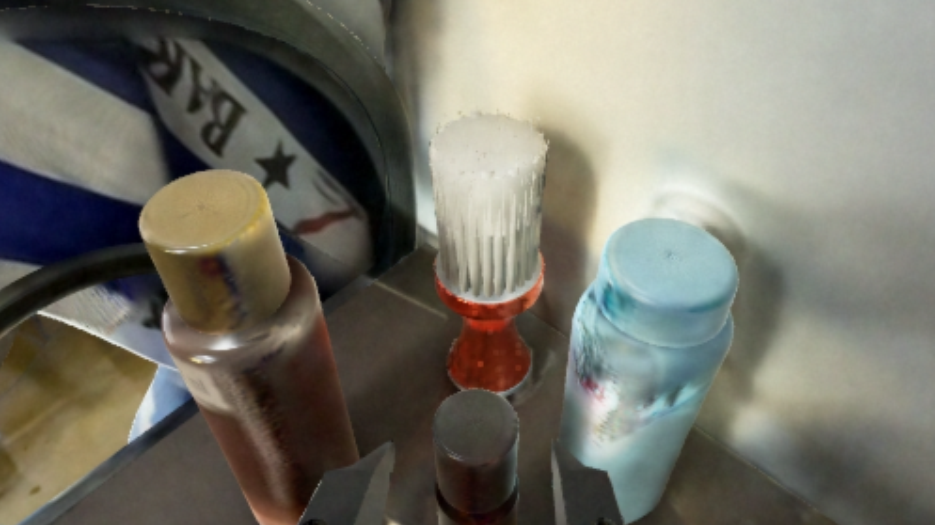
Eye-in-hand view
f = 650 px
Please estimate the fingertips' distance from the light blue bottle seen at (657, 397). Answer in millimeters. Around 70mm
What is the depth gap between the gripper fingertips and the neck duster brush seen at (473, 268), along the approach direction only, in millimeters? Around 92mm
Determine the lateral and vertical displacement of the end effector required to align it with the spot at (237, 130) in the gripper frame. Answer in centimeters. 11.5cm left, 9.9cm up
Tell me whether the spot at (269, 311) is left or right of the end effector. Left
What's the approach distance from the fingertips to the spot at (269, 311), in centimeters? Around 2.2cm
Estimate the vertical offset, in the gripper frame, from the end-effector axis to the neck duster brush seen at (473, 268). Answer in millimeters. 38mm up
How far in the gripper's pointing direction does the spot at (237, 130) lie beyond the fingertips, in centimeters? Around 12.6cm
